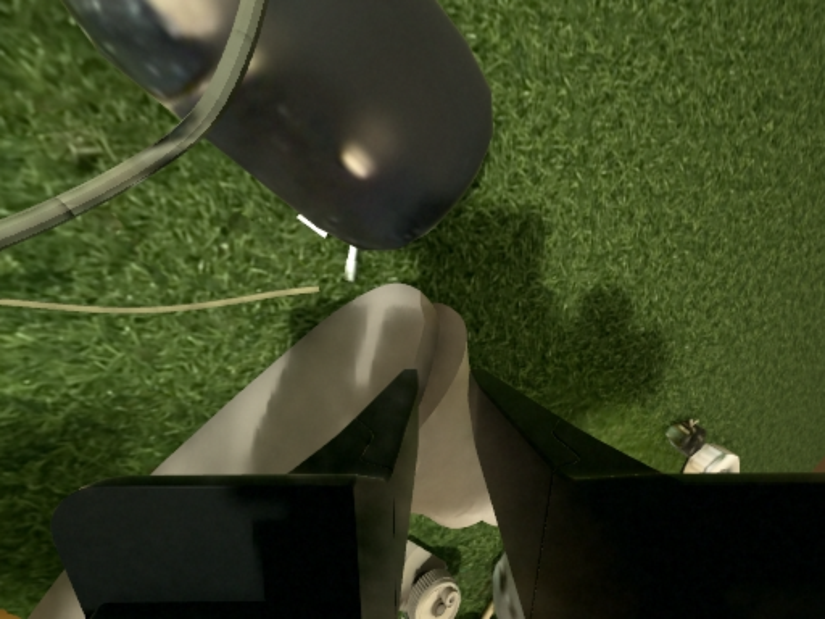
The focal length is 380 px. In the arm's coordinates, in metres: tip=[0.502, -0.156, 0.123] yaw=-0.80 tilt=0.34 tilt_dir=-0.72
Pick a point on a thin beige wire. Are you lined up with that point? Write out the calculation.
Thin beige wire: at (53, 307)
Spot straight below the gripper: (385, 321)
Error right in the picture ≈ -0.129 m
Error up in the picture ≈ 0.011 m
Picture right, in the arm's axes = (cos(yaw), sin(yaw)) = (cos(-0.80), sin(-0.80)) = (0.697, -0.717)
Picture up, in the arm's axes = (-sin(yaw), cos(yaw)) = (0.717, 0.697)
Move = error right × picture right + error up × picture up = -0.129 × (0.697, -0.717) + 0.011 × (0.717, 0.697) = (-0.082, 0.100) m
New position = tip + move = (0.502, -0.156) + (-0.082, 0.100) = (0.420, -0.056) m
Distance to move = √((-0.082)² + 0.100²) = 0.129 m
Lined up (within 0.02 m)? 0.129 ≥ 0.02, so no
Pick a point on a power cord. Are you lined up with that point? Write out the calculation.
Power cord: at (158, 155)
Spot straight below the gripper: (385, 321)
Error right in the picture ≈ -0.071 m
Error up in the picture ≈ 0.065 m
Picture right, in the arm's axes = (cos(yaw), sin(yaw)) = (cos(-0.80), sin(-0.80)) = (0.697, -0.717)
Picture up, in the arm's axes = (-sin(yaw), cos(yaw)) = (0.717, 0.697)
Move = error right × picture right + error up × picture up = -0.071 × (0.697, -0.717) + 0.065 × (0.717, 0.697) = (-0.003, 0.096) m
New position = tip + move = (0.502, -0.156) + (-0.003, 0.096) = (0.499, -0.060) m
Distance to move = √((-0.003)² + 0.096²) = 0.096 m
Lined up (within 0.02 m)? 0.096 ≥ 0.02, so no
